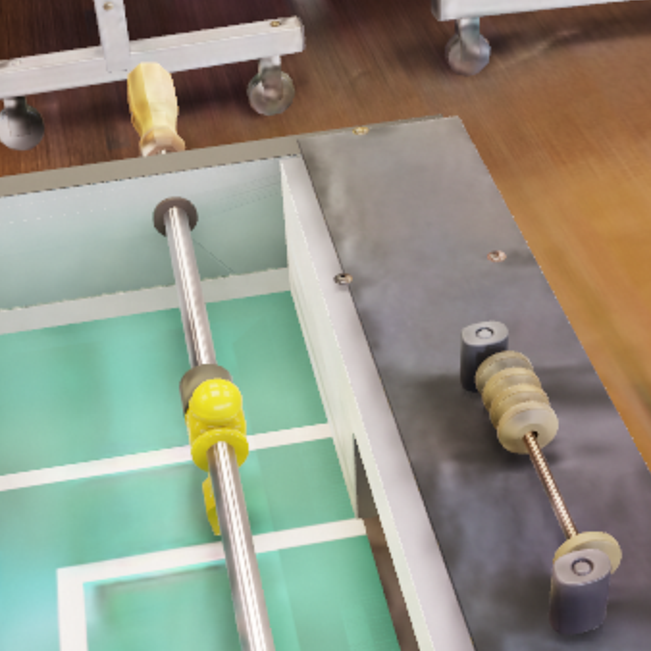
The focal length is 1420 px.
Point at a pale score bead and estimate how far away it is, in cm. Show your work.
Location: (534, 416)
Edge pixels: (497, 435), (556, 418)
Span in the image = sqrt((556 - 497)^2 + (435 - 418)^2) = 61 px
Real span ≈ 3.0 cm
Depth = focal length * real span / span in the image = 1420 * 3.0 / 61 = 69.8 cm
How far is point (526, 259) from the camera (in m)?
0.84
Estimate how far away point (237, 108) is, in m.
2.73
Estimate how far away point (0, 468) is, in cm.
89.6
